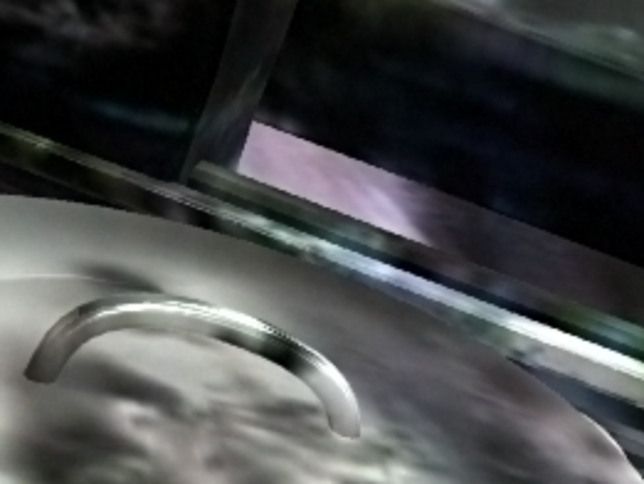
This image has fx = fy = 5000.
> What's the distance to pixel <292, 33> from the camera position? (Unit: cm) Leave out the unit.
94.0
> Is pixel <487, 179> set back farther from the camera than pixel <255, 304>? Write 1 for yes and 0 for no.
1
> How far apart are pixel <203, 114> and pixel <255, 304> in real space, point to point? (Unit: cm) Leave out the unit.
30.4
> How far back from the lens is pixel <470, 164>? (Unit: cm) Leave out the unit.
93.6
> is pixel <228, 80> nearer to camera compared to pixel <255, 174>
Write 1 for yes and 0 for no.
1
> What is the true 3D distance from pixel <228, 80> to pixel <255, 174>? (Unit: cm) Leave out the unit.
13.5
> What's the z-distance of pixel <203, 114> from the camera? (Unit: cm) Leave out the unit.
88.7
